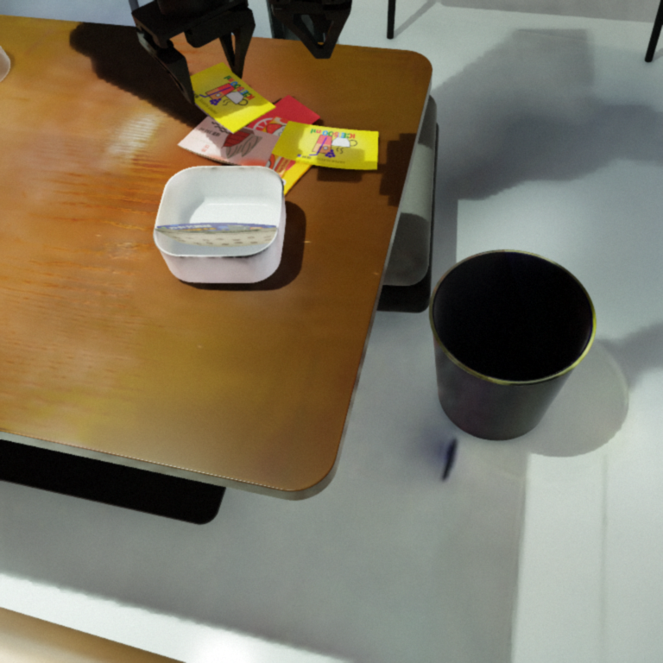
How much extra distance from the camera does the black round trash bin at pixel column 490, row 345 have compared with the white dish at pixel column 201, row 195, in cm? Reply in plain English.
The black round trash bin at pixel column 490, row 345 is 57.2cm farther back.
Please report the distance between the lens and the surface at column 525, row 263. Use cm. Reply in plain English.
I'd say 118.8cm.
Estimate depth: the yellow printed paper at pixel column 239, row 108. Use cm. Reply in plain English.
77.3cm or so.
Could you figure out which of the chair at pixel column 648, row 59 and the surface at column 236, row 148 is farther away? Reply in plain English.
The chair at pixel column 648, row 59 is farther.
From the camera, how far is the surface at column 223, row 46, in cm? Reply in plain English.
About 79.5cm.
Please report the distance between the lens and the surface at column 165, row 359. Use cm. Reply in plain English.
70.4cm or so.
Please report the distance between the lens and the surface at column 132, row 216. Use cm. Reply in plain English.
Approximately 81.0cm.
